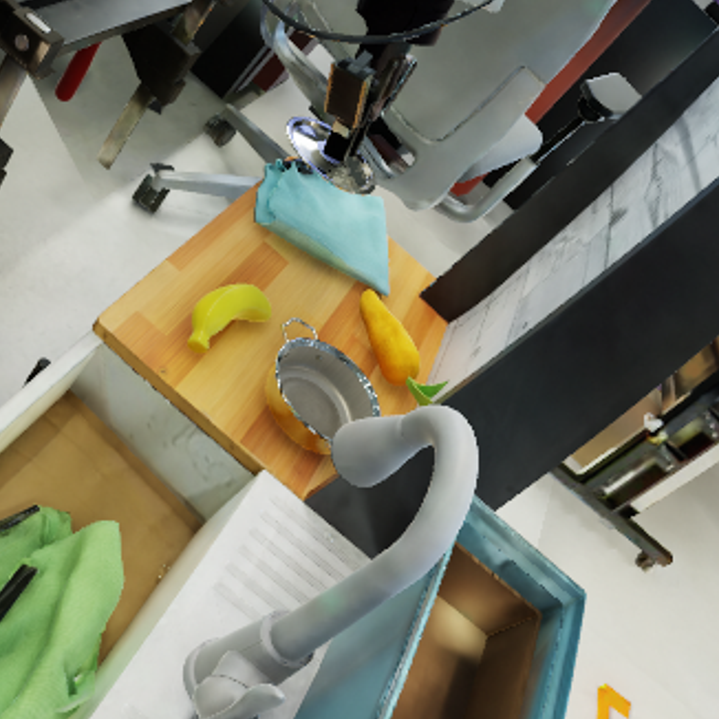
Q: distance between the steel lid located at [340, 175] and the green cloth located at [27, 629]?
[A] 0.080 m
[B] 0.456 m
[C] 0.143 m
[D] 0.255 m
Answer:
B
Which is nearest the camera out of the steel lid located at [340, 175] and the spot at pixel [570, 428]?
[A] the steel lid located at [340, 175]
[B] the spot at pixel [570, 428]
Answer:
B
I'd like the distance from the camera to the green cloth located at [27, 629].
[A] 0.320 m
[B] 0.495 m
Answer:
B
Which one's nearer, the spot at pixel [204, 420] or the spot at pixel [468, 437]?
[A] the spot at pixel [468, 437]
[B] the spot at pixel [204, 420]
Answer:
A
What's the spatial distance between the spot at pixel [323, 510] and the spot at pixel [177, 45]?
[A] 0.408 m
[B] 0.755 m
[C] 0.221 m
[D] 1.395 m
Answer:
A
